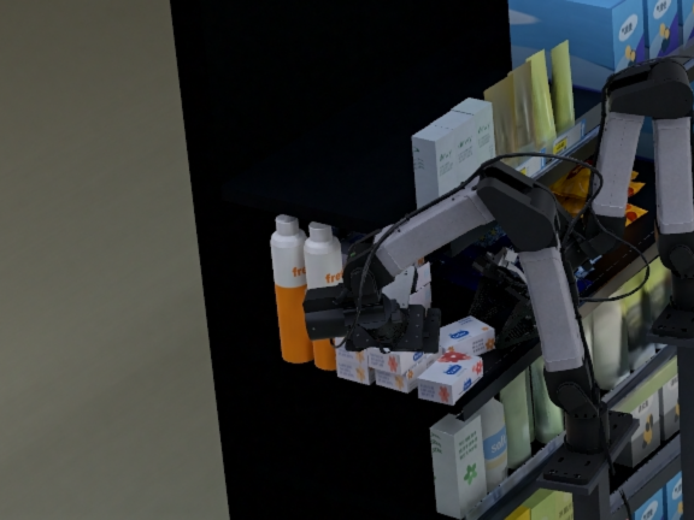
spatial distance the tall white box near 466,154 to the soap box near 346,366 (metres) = 0.4
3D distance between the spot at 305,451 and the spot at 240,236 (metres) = 0.4
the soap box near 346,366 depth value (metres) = 4.5
